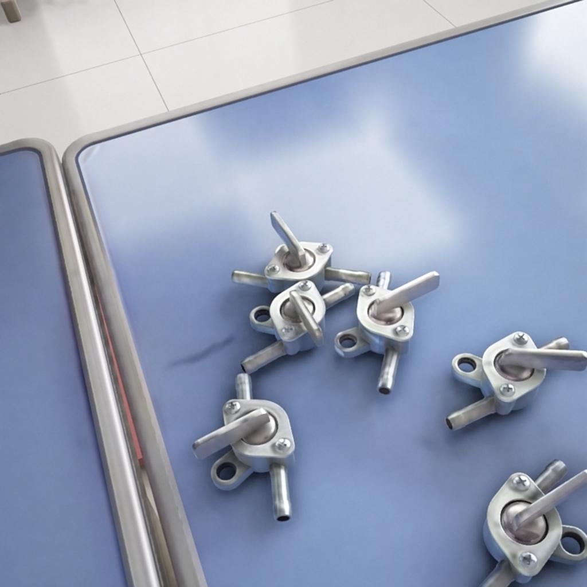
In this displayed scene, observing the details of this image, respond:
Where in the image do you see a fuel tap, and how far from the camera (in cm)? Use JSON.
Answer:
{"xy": [297, 331], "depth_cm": 25.0}

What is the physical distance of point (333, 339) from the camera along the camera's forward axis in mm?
266

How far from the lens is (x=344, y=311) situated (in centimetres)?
27.5

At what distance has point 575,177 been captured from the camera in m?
0.316

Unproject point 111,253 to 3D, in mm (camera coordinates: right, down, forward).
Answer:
(-82, -18, 308)

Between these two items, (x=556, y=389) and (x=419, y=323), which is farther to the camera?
(x=419, y=323)

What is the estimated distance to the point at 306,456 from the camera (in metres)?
0.234

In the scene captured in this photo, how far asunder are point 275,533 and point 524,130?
0.770 ft

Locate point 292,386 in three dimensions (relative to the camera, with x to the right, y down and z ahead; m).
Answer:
(-0.001, 0.034, 0.253)

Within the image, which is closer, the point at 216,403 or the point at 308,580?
the point at 308,580

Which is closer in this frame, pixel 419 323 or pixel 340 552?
pixel 340 552

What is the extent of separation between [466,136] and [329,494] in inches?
7.95

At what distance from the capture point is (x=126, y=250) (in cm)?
30.9

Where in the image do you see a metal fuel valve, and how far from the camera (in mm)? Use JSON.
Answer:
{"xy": [514, 528], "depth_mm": 195}

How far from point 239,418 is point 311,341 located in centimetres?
4.5

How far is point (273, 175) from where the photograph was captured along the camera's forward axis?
0.335 m

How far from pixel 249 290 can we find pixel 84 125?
1541 mm

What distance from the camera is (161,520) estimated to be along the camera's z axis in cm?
22.3

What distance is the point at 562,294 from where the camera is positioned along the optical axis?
27.1 cm
